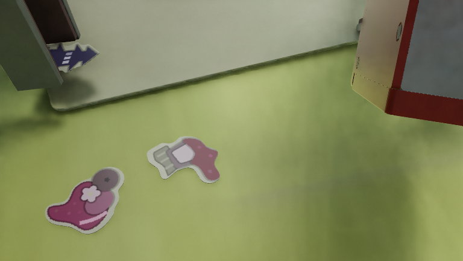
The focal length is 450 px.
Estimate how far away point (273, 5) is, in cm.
28.3
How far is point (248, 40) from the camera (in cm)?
26.0
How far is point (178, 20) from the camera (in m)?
0.267
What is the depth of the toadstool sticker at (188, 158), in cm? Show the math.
Actual size ≈ 3.0 cm
Edges: (147, 155), (214, 161)
Size in pixels = √((214 - 147)² + (161 - 155)²) = 67 px
Depth = focal length · actual size / size in pixels = 450 · 3.0 / 67 = 20.1 cm
